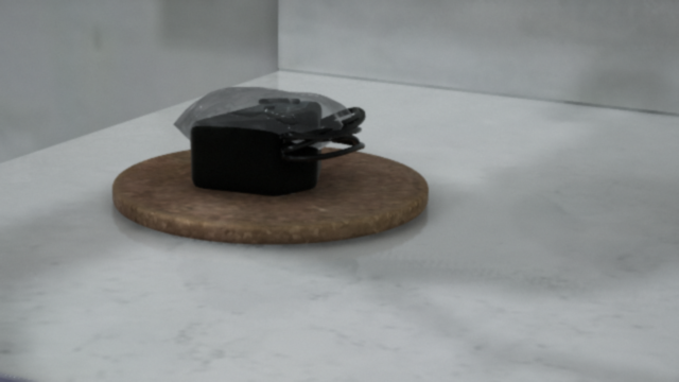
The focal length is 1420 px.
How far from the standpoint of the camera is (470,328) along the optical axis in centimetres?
64.0

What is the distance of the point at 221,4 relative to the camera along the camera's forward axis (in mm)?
1254

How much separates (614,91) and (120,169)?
408mm

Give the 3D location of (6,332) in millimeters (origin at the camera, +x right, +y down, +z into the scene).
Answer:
(-147, 62, 625)

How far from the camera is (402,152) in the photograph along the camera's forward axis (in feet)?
3.125

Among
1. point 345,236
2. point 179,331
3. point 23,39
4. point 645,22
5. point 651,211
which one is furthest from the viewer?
point 23,39

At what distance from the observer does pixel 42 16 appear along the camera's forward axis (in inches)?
52.95

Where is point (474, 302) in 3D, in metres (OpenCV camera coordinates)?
(0.064, 0.053, 0.672)

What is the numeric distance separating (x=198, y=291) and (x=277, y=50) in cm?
58.4

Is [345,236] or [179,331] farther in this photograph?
[345,236]

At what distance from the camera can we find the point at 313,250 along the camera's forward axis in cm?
74.4

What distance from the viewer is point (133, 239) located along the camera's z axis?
758 millimetres

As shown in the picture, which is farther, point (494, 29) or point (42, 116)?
point (42, 116)

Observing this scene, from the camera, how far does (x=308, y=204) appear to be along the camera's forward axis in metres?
0.789

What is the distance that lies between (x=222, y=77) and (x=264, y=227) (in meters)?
0.541

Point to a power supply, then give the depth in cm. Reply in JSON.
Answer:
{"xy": [242, 155], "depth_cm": 79.8}

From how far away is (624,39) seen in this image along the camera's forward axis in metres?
1.082

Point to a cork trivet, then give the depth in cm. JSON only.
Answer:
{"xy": [370, 189], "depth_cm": 82.1}

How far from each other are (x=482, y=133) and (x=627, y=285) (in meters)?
0.326
